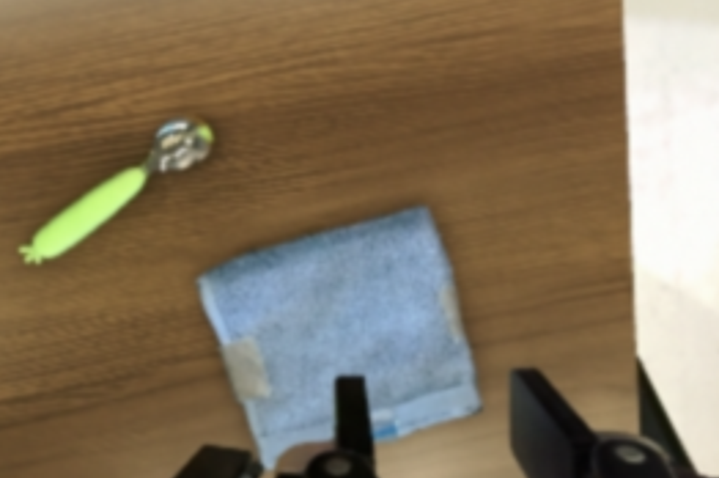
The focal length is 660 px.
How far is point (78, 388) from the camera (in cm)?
47.1
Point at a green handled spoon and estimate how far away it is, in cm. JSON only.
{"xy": [177, 141], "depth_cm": 42.6}
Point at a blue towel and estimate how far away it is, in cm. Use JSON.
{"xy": [402, 325], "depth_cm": 46.4}
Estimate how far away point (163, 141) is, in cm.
42.4
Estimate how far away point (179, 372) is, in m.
0.472
